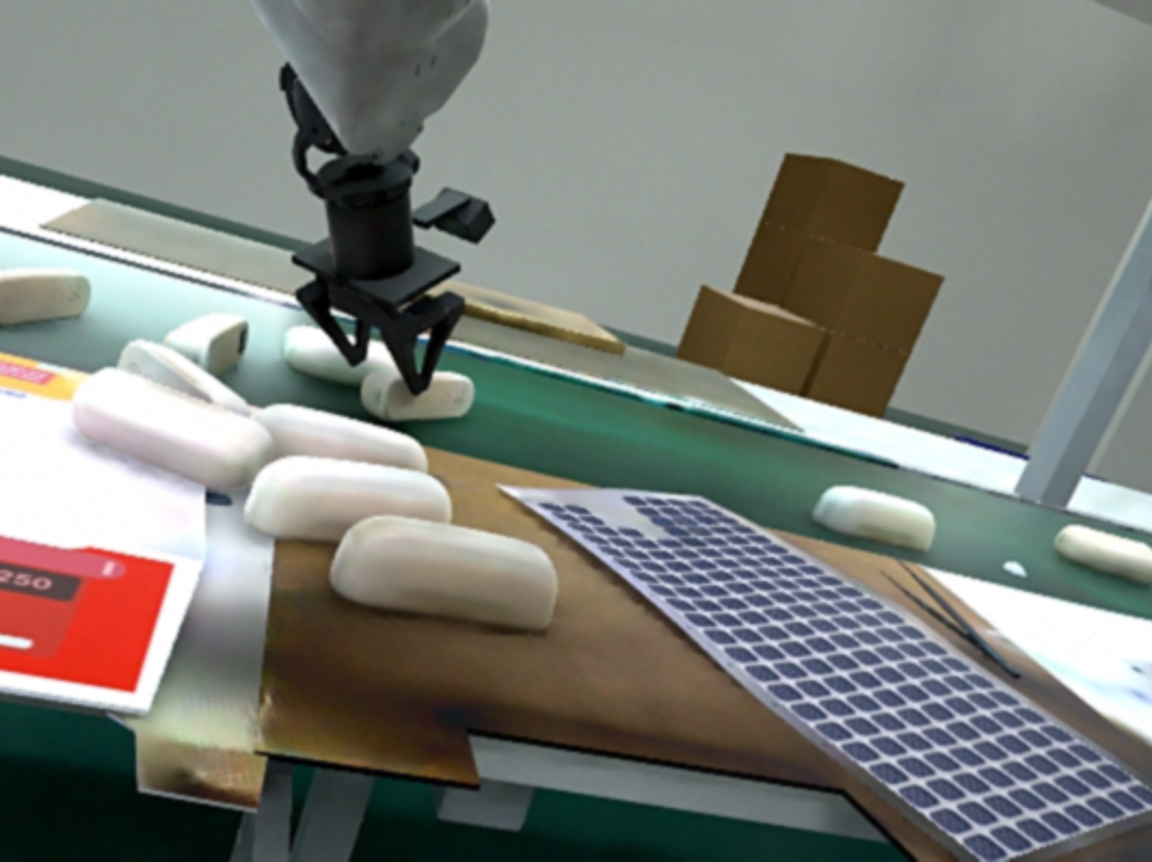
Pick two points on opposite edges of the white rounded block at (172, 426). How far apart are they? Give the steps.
Real size ~ 4.3 cm
Opposite edges: (157, 468), (185, 394)
Size in the image = sqrt((185 - 157)**2 + (468 - 394)**2) = 79 px
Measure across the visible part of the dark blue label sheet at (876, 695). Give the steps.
Real size ~ 34.9 cm
Opposite edges: (577, 488), (1090, 844)
Size in the image = sqrt((1090 - 577)**2 + (844 - 488)**2) = 624 px
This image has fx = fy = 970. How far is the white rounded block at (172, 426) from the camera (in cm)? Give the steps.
Distance = focal length * real size / size in the image = 970 * 4.3 / 79 = 52.8 cm
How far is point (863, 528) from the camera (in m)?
0.80
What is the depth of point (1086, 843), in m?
0.43
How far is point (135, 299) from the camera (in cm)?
83.8
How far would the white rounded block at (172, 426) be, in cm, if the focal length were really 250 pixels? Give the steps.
Distance = focal length * real size / size in the image = 250 * 4.3 / 79 = 13.6 cm
